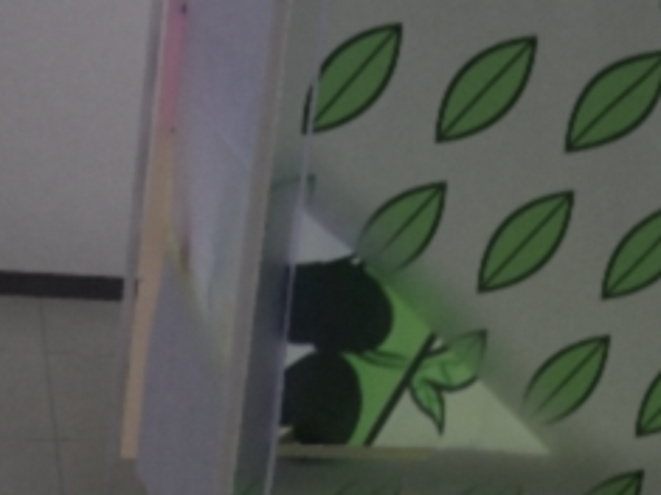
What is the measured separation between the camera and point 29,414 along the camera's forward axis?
3.637 m

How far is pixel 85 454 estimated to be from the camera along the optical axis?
11.349 ft

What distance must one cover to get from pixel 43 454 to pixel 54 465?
0.214 feet

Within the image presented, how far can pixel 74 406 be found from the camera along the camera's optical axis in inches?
146.80

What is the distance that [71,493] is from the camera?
324.9 centimetres

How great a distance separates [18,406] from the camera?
3678mm

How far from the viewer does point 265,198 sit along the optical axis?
66.39 inches

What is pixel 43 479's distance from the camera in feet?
10.815

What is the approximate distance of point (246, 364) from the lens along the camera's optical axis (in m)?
1.742

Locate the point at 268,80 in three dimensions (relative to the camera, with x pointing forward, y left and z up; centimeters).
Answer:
(164.4, 7.1, 19.3)

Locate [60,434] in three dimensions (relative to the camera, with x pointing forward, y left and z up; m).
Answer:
(3.548, 0.673, -0.466)

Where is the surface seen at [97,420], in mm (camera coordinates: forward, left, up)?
(3662, 600, -444)

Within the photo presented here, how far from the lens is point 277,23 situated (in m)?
1.626
